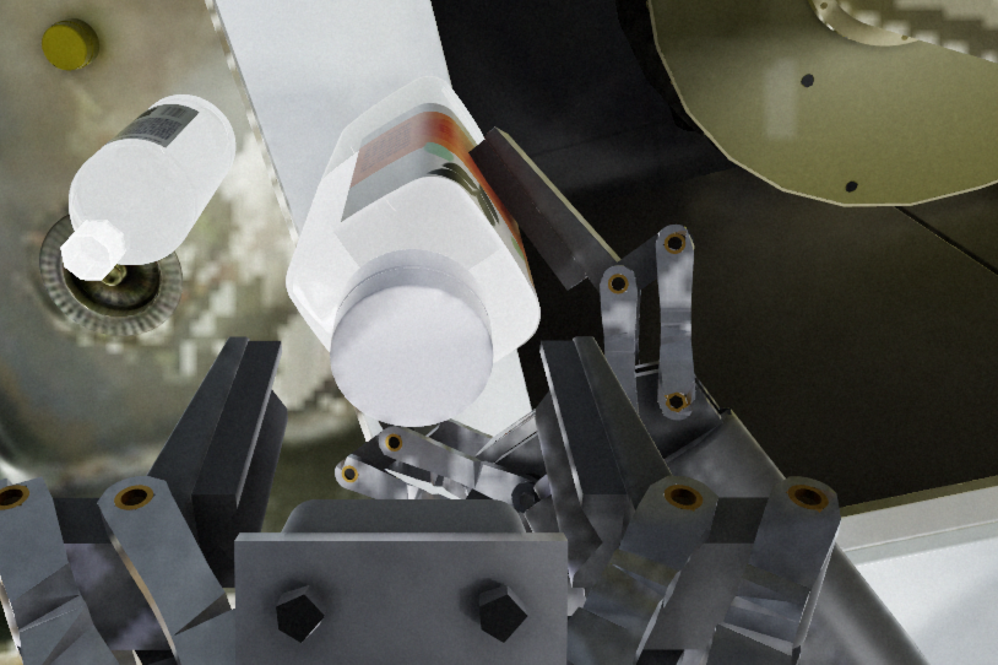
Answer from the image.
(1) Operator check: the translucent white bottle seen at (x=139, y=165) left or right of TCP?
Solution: left
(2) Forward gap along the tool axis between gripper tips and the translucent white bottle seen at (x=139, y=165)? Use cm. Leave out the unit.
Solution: 24
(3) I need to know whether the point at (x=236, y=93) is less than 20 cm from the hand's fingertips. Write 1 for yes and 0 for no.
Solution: 0
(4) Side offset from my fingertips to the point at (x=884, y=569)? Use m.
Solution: right 0.29
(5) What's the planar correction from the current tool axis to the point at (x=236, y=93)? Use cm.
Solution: left 12, down 2
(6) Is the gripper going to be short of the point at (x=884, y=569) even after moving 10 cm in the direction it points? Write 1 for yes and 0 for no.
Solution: 1
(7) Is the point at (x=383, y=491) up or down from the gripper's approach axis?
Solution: down
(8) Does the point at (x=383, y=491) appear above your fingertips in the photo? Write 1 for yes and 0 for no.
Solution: 0
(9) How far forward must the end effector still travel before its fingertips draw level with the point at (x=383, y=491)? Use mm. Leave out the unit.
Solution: 47
